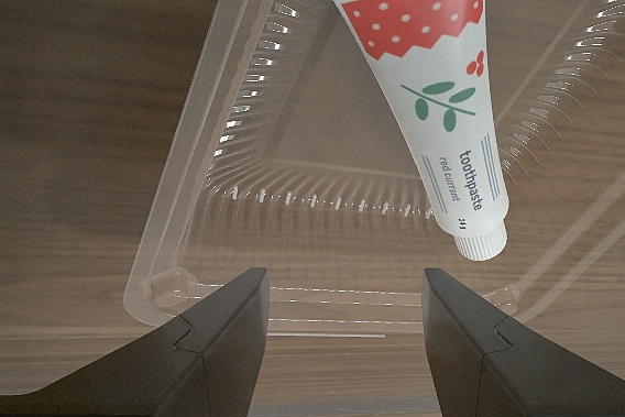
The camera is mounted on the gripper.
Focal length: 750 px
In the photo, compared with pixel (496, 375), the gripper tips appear higher.
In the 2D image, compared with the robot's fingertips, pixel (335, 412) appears lower.
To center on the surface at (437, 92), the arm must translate right.
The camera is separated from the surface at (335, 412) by 15 inches.
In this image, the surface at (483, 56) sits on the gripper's right.
